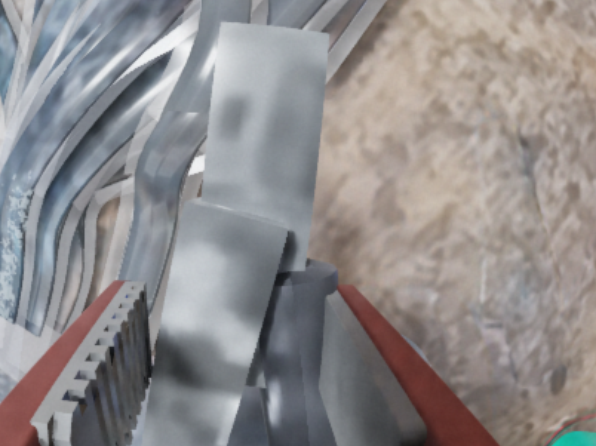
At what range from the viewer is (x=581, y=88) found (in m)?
0.204

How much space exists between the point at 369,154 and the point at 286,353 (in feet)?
0.501

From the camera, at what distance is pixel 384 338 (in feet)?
0.172

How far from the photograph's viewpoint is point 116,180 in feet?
0.604

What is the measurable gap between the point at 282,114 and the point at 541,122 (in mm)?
213

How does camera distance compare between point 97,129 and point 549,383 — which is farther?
point 549,383

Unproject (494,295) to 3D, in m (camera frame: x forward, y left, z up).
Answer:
(0.210, -0.120, -0.040)

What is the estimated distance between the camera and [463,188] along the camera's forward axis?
20.5 centimetres

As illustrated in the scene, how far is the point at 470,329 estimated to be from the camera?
0.211 meters

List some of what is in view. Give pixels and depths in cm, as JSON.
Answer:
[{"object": "long flat strap", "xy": [365, 6], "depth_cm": 17.6}]

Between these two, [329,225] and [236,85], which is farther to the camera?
[329,225]

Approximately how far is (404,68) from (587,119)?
138 millimetres

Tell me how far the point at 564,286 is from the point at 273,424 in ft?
0.758

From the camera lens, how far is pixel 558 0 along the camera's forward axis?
7.83 inches

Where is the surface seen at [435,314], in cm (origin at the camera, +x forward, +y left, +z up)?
(21.0, -8.1, -5.1)

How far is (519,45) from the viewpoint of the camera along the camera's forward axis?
0.200 meters

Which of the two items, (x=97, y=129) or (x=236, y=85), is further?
(x=97, y=129)

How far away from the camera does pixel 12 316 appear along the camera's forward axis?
180 mm
